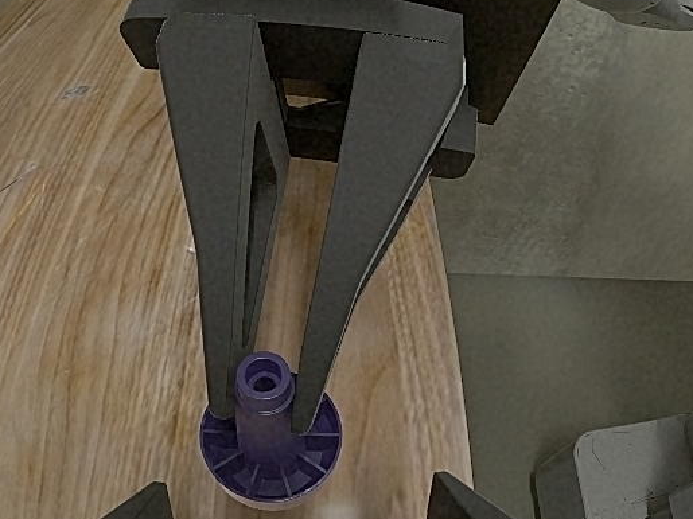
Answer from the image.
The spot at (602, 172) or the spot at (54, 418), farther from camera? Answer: the spot at (602, 172)
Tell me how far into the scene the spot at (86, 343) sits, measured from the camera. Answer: ~23.1cm
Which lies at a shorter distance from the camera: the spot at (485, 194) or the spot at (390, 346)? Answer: the spot at (390, 346)
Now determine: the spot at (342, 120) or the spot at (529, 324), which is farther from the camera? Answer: the spot at (529, 324)
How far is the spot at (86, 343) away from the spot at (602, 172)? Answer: ~113.9cm
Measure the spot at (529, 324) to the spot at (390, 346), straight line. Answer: ~115.2cm
